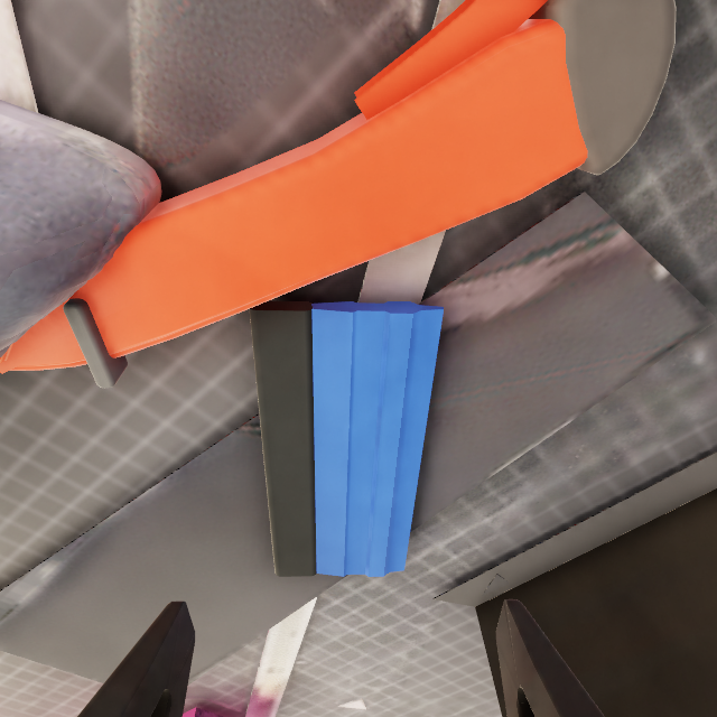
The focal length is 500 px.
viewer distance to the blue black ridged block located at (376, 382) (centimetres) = 11.9
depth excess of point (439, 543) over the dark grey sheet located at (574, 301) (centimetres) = 5.7
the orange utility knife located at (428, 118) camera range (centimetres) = 7.8
